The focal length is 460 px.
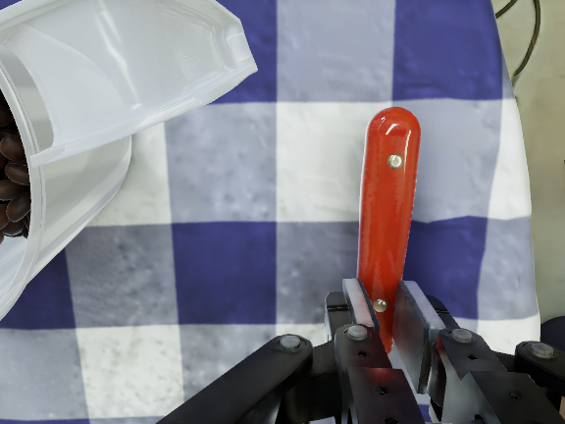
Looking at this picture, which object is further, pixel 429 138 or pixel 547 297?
pixel 547 297

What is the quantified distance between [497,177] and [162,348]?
5.85 inches

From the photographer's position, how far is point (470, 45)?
6.28 inches

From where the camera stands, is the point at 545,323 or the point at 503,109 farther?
the point at 545,323

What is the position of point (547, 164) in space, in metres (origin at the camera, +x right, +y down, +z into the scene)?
(0.539, -0.097, 0.924)

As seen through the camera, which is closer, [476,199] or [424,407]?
[476,199]

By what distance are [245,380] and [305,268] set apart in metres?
0.083

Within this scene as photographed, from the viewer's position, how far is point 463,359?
0.111 metres

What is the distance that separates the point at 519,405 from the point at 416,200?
9.6 centimetres

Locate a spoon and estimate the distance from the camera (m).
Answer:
[398,147], 0.144 m

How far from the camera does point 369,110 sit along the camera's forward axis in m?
0.165

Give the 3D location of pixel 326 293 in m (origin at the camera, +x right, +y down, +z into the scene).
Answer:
(0.018, 0.033, 0.183)

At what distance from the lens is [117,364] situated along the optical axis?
19.1 centimetres

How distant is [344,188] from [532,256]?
0.081 m

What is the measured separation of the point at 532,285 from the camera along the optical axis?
0.603 feet

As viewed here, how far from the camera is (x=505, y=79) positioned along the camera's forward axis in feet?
0.534

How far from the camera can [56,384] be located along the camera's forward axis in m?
0.194

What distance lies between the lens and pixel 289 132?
0.167m
